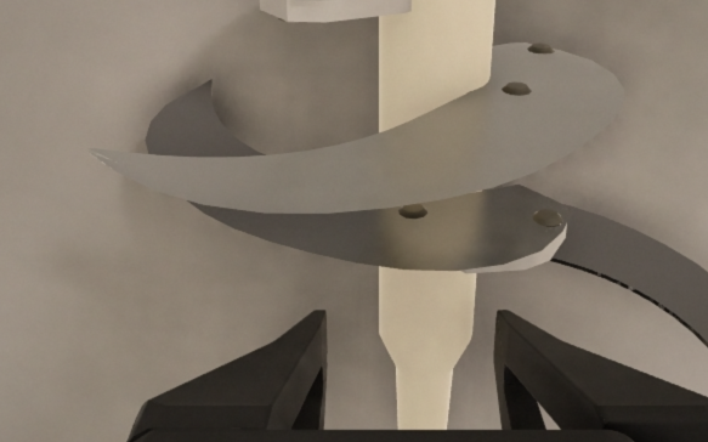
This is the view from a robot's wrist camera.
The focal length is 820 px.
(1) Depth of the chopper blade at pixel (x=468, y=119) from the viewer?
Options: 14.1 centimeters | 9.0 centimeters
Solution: 14.1 centimeters
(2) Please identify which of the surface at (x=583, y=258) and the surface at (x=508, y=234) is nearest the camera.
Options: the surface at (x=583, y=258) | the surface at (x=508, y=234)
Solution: the surface at (x=508, y=234)
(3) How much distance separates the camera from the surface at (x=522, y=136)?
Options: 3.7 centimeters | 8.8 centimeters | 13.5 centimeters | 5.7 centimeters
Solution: 13.5 centimeters
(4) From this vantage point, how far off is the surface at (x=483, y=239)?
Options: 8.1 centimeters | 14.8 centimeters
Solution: 14.8 centimeters
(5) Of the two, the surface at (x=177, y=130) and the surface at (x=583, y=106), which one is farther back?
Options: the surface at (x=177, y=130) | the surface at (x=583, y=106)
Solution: the surface at (x=177, y=130)
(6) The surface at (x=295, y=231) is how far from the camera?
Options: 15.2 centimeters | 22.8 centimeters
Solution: 15.2 centimeters
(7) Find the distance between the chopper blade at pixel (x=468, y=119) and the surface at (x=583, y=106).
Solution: 2.3 centimeters
